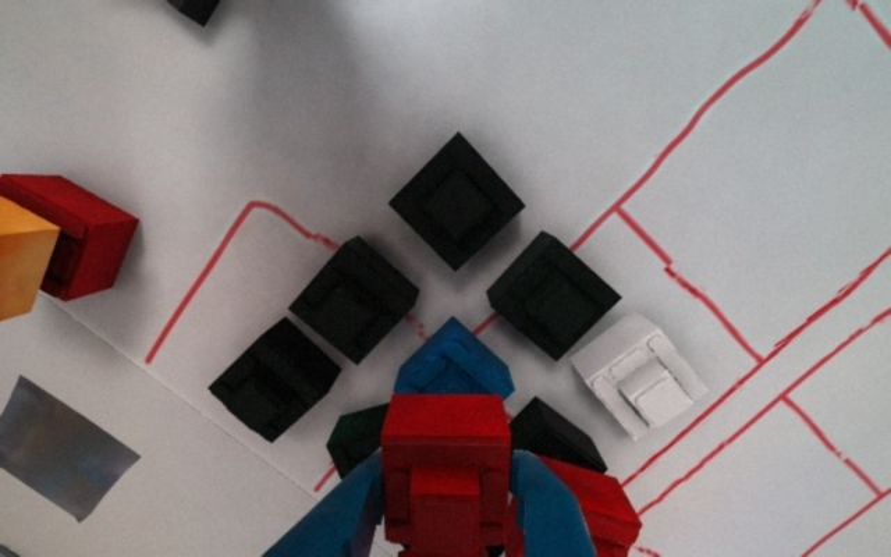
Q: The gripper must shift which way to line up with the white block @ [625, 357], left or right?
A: Right.
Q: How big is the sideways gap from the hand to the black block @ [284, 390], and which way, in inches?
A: Left: 2.3 inches.
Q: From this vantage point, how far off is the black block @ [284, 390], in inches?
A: 5.4 inches.
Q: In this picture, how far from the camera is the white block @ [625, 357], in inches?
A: 5.3 inches.
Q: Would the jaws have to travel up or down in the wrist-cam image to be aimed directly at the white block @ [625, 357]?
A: Up.
